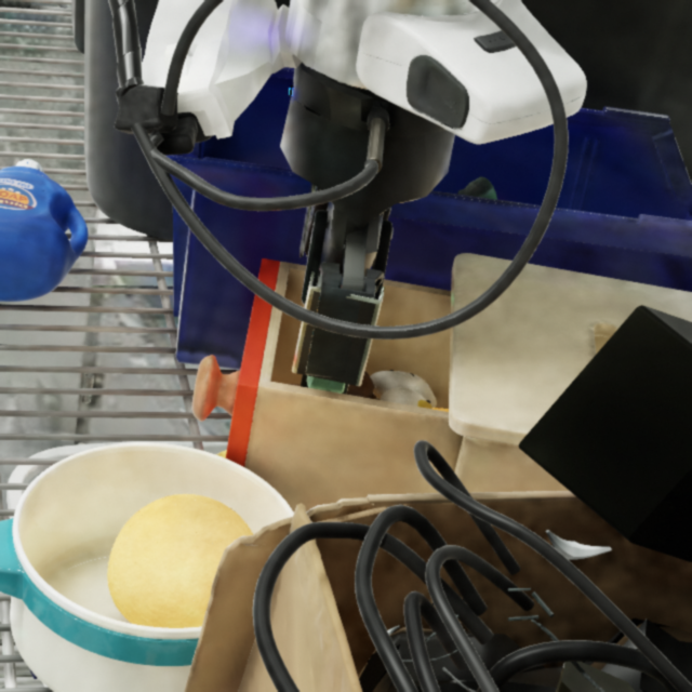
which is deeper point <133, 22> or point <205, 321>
Point <205, 321> is the farther one.
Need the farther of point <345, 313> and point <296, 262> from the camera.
Point <296, 262> is farther.
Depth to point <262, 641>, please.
Approximately 50.0 cm.
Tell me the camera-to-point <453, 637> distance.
Its depth is about 49.3 cm.
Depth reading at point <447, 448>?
Point <447, 448> sits about 84.5 cm away.
